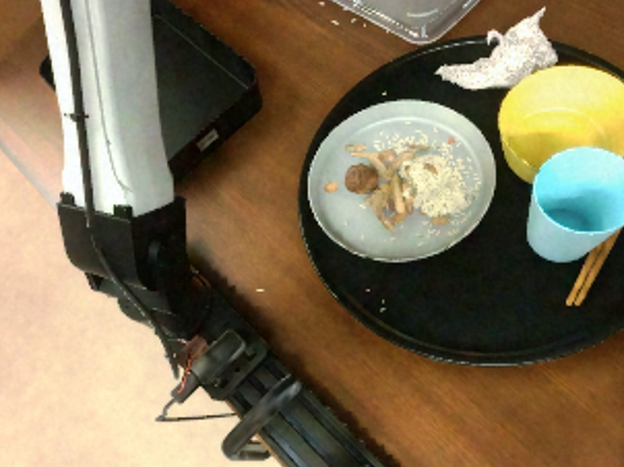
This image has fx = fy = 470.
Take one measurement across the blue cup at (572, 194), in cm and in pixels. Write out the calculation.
Real size ≈ 7.8 cm
Opposite edges: (547, 160), (605, 237)
Size in the image = sqrt((605 - 547)^2 + (237 - 160)^2) = 96 px
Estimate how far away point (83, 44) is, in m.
0.279
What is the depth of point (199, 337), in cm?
43.1
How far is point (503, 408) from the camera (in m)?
0.405
